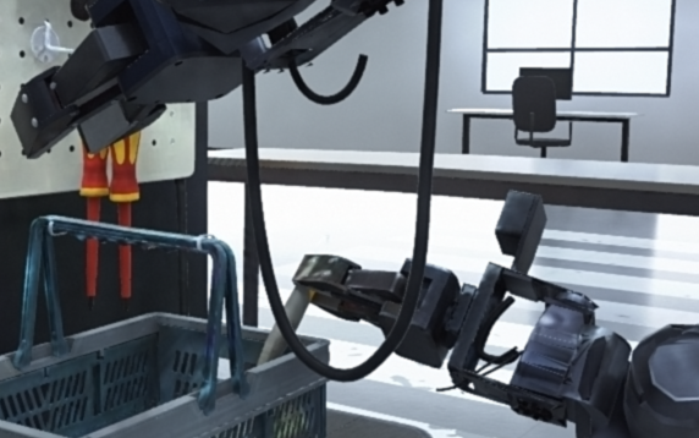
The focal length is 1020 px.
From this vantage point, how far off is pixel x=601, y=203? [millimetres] Approximately 1718 mm
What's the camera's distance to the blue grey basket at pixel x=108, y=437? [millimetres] Approximately 635 mm
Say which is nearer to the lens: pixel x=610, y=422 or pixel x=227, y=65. Pixel x=227, y=65
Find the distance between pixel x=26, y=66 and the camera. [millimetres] Approximately 902 mm
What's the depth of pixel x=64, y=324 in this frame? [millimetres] Approximately 1044 mm
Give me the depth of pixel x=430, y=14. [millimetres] Approximately 460 mm
